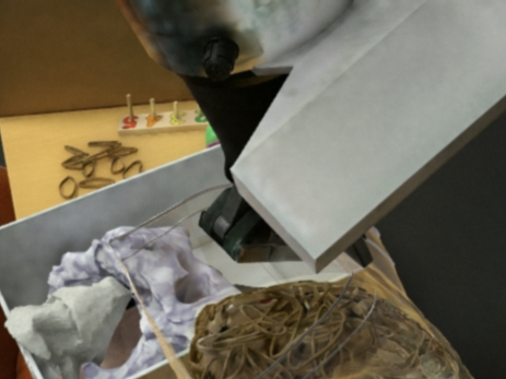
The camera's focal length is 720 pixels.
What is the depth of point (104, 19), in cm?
125.2
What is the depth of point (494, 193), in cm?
73.2
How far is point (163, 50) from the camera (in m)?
0.246
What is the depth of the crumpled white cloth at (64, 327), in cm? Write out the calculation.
Real span ≈ 10.9 cm
Edges: (38, 357), (112, 276)
Apparent span = √((112 - 38)² + (357 - 276)²) = 110 px
Distance from the camera = focal length · real span / apparent span = 720 · 10.9 / 110 = 71.3 cm
